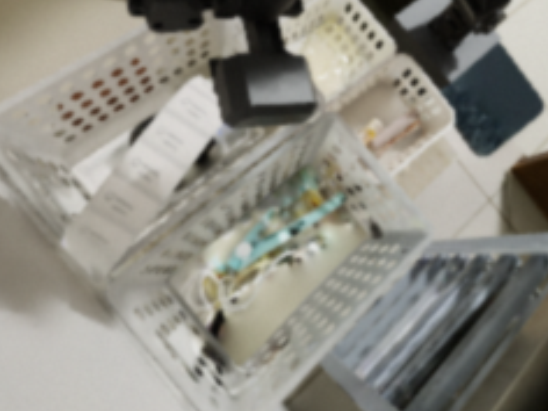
the white perforated basket near (231, 402) depth estimate	48 centimeters
the surface at (446, 377)-the teal strip near (242, 249) closer to camera	the teal strip near (242, 249)
the surface at (82, 161) depth estimate	53 centimeters
the surface at (205, 166) depth	52 centimeters
the white perforated basket near (231, 402) to the surface at (91, 140) straight line	34 centimeters
additional distance the surface at (226, 388) beyond the surface at (117, 251)	8 centimeters
depth to the surface at (91, 140)	56 centimeters
